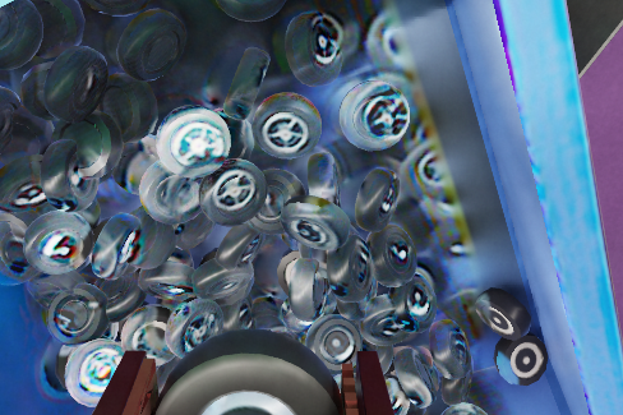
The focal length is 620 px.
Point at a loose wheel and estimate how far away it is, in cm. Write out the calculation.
Location: (290, 116)
Edge pixels: (252, 125), (321, 125)
Span in pixels = 321 - 252 = 69 px
Real span ~ 3.4 cm
Depth = focal length * real span / span in pixels = 620 * 3.4 / 69 = 30.6 cm
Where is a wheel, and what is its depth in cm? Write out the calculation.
Location: (224, 192)
Edge pixels: (206, 215), (261, 171)
Span in pixels = sqrt((261 - 206)**2 + (215 - 171)**2) = 70 px
Real span ~ 3.4 cm
Depth = focal length * real span / span in pixels = 620 * 3.4 / 70 = 30.1 cm
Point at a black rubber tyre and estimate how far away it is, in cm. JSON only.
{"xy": [304, 374], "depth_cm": 10.9}
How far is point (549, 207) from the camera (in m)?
0.208
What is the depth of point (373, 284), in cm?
36.7
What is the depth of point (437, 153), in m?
0.325
